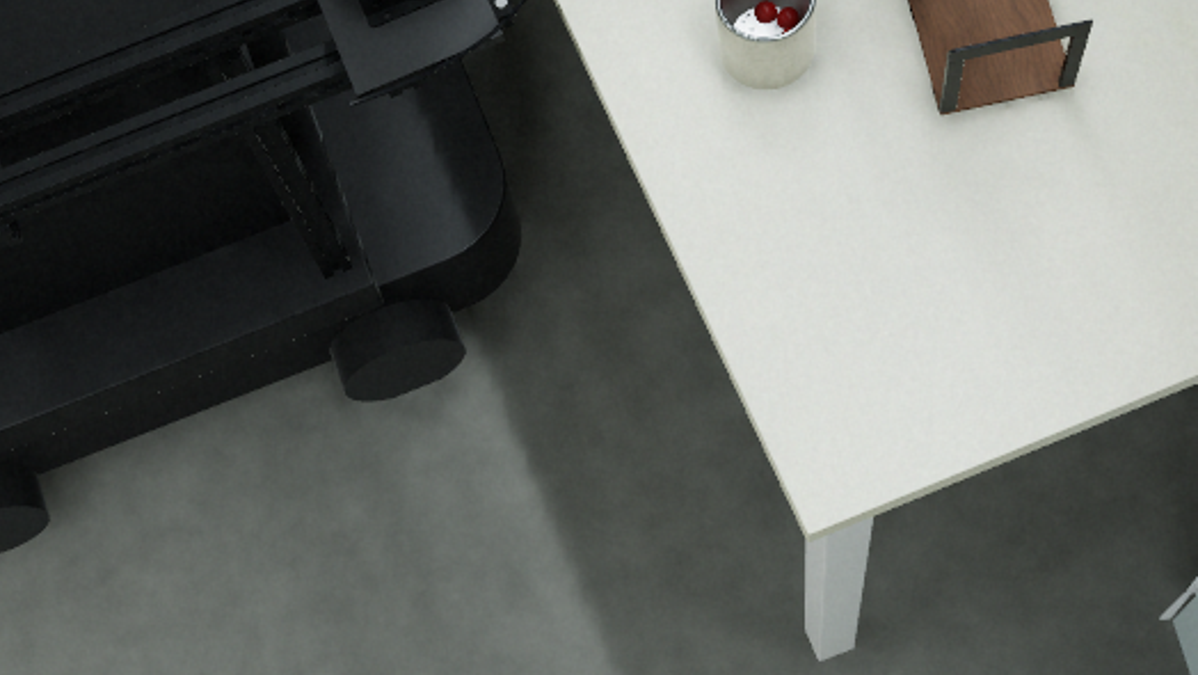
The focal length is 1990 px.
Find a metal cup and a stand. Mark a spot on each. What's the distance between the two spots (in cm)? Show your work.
Metal cup: at (762, 46), depth: about 139.5 cm
Stand: at (1002, 19), depth: about 144.4 cm
Difference in the image plane: about 18.3 cm
Depth difference = 144.4 - 139.5 = 4.9 cm
Total distance = sqrt(difference in the image plane^2 + depth difference^2) = sqrt(18.3^2 + 4.9^2) = 18.9 cm
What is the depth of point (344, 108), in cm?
214.9
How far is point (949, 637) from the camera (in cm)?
204.2
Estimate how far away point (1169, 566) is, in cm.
203.2
